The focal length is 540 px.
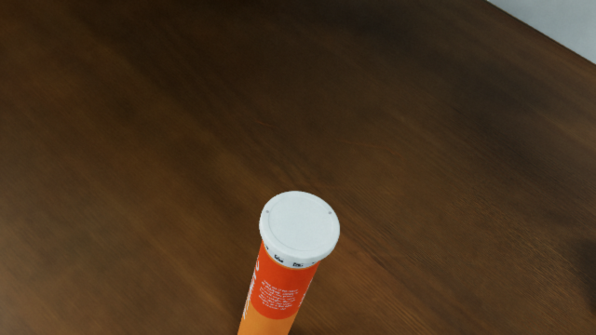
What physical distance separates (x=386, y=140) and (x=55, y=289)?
0.281m

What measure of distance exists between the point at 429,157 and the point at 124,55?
0.917 feet

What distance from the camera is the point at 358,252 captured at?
38.9cm

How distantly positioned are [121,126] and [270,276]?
0.235 metres

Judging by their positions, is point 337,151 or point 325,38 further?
point 325,38

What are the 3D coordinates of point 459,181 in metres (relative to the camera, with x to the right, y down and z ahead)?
(0.135, 0.012, 0.455)

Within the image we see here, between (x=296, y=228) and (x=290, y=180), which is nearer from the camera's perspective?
(x=296, y=228)

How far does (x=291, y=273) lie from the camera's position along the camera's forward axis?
0.764ft

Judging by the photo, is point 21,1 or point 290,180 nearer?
point 290,180

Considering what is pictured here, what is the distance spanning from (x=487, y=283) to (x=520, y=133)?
0.593 ft

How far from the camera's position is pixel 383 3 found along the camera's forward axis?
2.020 ft

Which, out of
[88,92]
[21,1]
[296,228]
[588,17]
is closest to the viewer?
[296,228]

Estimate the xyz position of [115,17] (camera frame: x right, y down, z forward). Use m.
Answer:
(-0.170, -0.140, 0.507)

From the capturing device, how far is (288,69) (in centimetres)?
50.7

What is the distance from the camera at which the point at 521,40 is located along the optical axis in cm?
62.2

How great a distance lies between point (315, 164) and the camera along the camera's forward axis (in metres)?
0.436

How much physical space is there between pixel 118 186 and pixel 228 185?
0.078 m

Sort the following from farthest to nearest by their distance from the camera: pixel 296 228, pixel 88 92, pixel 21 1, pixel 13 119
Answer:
1. pixel 21 1
2. pixel 88 92
3. pixel 13 119
4. pixel 296 228

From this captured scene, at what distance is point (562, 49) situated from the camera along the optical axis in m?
0.626

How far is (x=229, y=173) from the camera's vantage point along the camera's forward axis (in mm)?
413

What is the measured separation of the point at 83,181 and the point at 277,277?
0.205 meters

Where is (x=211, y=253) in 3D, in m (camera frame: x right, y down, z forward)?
(-0.058, 0.058, 0.365)

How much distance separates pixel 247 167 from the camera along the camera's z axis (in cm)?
42.0
